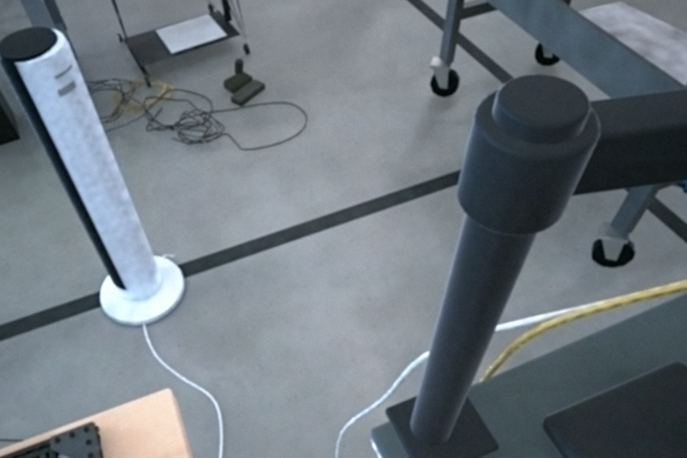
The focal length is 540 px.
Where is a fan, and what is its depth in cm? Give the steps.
Pixel: (124, 241)
Opposite edges: (14, 31), (156, 319)
Span in pixels = sqrt((156 - 14)^2 + (319 - 31)^2) = 321 px
True span ≈ 93.7 cm
Distance from the camera = focal length * true span / span in pixels = 540 * 93.7 / 321 = 157.6 cm
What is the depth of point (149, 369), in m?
1.752
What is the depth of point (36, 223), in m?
2.179
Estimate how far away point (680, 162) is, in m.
0.274
